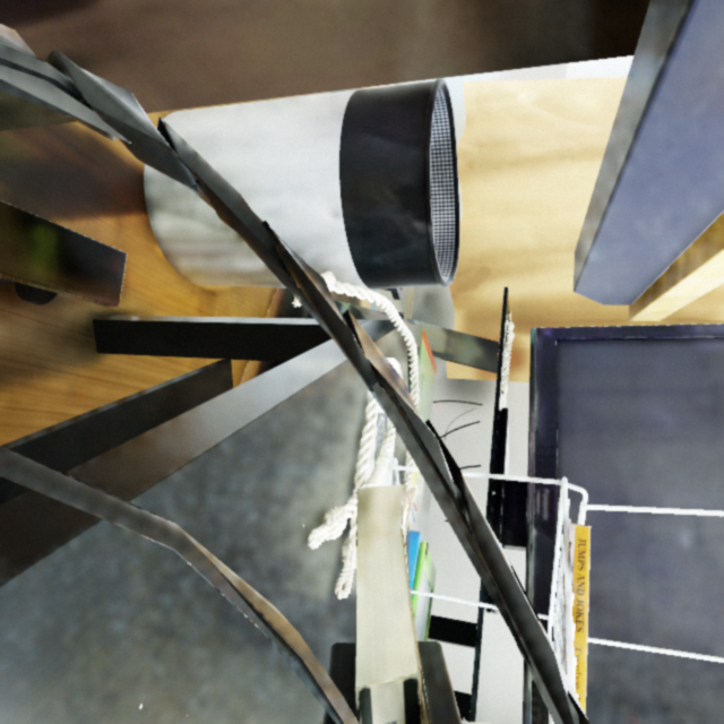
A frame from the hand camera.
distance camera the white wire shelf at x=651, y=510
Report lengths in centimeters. 52.4
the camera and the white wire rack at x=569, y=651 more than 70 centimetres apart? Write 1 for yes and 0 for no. 0
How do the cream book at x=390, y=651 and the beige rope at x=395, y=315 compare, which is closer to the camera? cream book
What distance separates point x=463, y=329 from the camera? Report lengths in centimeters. 175.9
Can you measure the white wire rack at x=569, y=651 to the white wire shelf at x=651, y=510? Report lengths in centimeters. 20.4
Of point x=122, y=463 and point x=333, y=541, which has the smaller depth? point x=122, y=463
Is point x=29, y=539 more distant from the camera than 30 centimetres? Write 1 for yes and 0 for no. 0
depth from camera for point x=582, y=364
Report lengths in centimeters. 135.3
